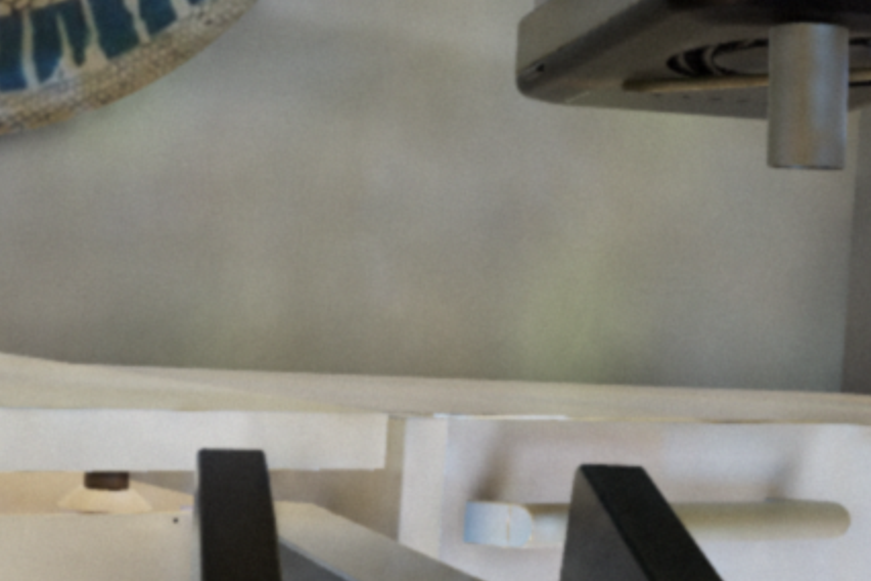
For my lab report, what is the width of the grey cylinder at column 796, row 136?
2.7 cm.

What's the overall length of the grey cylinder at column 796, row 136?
5.2 cm.

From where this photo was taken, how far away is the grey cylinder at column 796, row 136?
55.9 cm.

